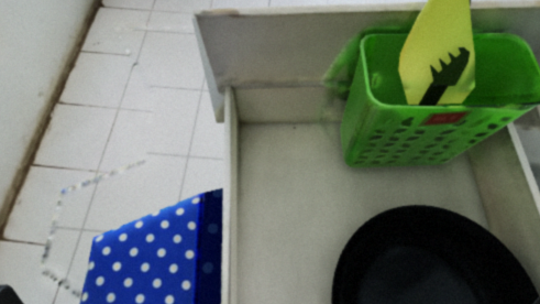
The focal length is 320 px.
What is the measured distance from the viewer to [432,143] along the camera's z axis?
36.1 cm

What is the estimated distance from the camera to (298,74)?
1.242 feet

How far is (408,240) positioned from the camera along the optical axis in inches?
14.58

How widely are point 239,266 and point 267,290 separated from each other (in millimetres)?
42

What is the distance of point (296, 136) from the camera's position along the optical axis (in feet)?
1.456

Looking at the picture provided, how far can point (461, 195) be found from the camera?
41.0cm

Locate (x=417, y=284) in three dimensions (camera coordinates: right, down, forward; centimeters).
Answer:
(16.4, 14.8, 35.6)

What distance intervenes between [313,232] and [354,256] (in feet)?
0.185

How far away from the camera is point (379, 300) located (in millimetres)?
347

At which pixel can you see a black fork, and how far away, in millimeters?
(440, 78), 340 millimeters

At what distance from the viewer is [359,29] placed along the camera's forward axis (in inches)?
12.81

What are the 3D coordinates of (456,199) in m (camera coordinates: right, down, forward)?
(0.233, 0.061, 0.407)

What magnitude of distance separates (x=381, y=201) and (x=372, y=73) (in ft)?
0.507

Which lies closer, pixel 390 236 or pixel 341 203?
pixel 390 236

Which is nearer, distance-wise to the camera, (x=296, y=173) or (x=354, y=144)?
(x=354, y=144)

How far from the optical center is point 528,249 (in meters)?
0.334

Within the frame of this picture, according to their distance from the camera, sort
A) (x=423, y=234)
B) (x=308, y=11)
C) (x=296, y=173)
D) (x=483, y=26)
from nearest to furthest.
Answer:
(x=308, y=11), (x=483, y=26), (x=423, y=234), (x=296, y=173)

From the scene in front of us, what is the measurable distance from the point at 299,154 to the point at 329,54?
0.135 m
